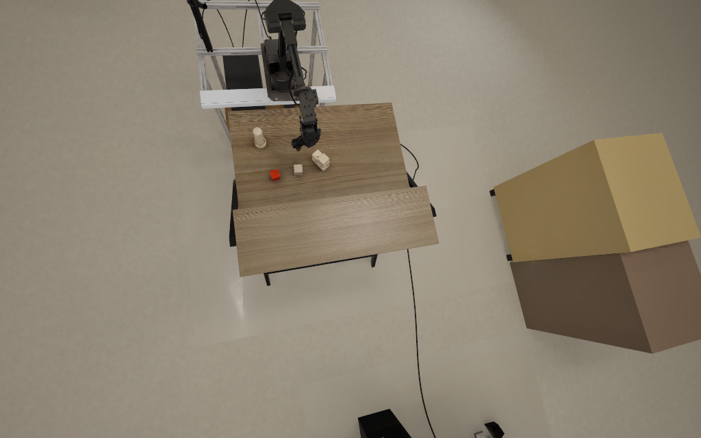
How far is pixel <284, 61> from me, looking through this camera?
[A] 1034 millimeters
[B] 1942 millimeters

[A] 1034 millimeters

i need the depth for pixel <283, 122>
[A] 2252 millimeters
[B] 1132 millimeters

[B] 1132 millimeters

Looking at this photo, what's the depth of pixel <272, 137>?
[A] 2083 millimeters
[B] 1113 millimeters

[B] 1113 millimeters

Between pixel <346, 114> and pixel <286, 5>, how far is it?
[A] 1516 millimeters
[B] 821 millimeters
[C] 445 millimeters
[D] 2799 millimeters

[C] 445 millimeters

So how far away from us is pixel <283, 110> in this picture?
[A] 703 millimeters
[B] 1142 millimeters

[B] 1142 millimeters

How far away does pixel <346, 114> sit from the point where this was shot?
[A] 142 millimeters
[B] 585 millimeters
[C] 1186 millimeters
[D] 288 millimeters

[C] 1186 millimeters

Measured from the camera, is pixel <286, 5> farther than pixel <365, 172>?
[A] No
[B] Yes

[A] No

How far do you reckon pixel <283, 122> is from pixel <284, 61>?
[A] 201 millimeters
[B] 110 millimeters

[A] 201 millimeters

